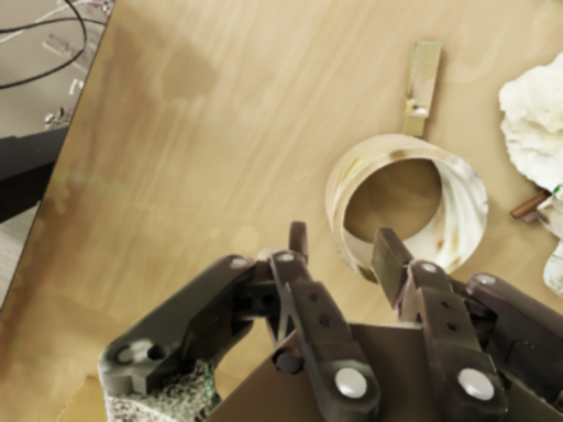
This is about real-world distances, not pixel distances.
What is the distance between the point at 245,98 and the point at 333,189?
3.27 inches

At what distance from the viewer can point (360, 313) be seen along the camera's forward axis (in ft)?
0.93

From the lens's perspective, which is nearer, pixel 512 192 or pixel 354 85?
pixel 354 85

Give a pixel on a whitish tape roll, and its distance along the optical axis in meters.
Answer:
[461,213], 0.217 meters

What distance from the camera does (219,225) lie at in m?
0.26

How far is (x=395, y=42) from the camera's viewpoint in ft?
0.70

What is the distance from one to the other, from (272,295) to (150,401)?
0.05 meters

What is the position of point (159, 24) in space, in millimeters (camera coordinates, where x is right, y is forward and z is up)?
(-75, 212, 115)

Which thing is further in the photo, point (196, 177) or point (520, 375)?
point (196, 177)

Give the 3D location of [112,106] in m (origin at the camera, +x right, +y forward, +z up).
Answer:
(-0.113, 0.230, 0.070)

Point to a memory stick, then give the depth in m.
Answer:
(414, 115), 0.220 m

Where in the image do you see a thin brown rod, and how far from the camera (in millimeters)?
(522,210), 241 millimeters

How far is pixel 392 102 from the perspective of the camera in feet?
0.74

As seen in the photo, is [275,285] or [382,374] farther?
[275,285]

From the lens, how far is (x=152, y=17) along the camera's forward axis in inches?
8.28

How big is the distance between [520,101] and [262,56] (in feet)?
0.52

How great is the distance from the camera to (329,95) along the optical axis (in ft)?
0.73

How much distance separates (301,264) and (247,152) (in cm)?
13.5

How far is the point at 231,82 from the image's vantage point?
223 millimetres

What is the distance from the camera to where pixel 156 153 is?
0.788 feet
